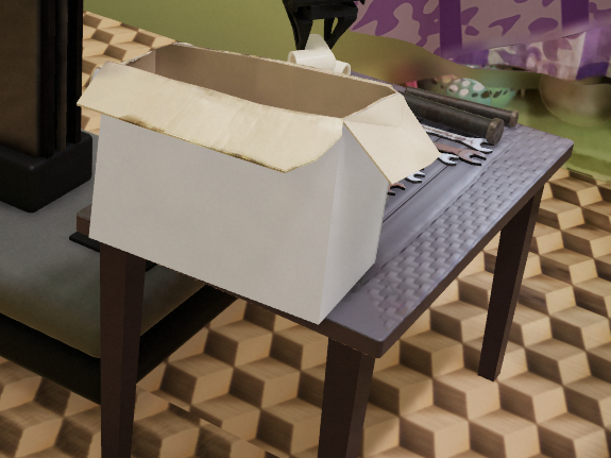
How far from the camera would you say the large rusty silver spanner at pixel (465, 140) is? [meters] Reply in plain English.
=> Depth: 1.77 meters.
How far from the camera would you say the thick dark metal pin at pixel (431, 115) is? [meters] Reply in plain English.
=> Depth: 1.81 meters.
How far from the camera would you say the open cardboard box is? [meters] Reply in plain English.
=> Depth: 1.35 meters.
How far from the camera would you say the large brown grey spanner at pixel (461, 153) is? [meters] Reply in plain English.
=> Depth: 1.73 meters.
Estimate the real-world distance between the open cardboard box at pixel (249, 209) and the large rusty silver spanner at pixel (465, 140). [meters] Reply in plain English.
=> About 0.53 meters apart.
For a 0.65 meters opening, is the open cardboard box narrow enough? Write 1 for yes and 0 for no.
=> 1
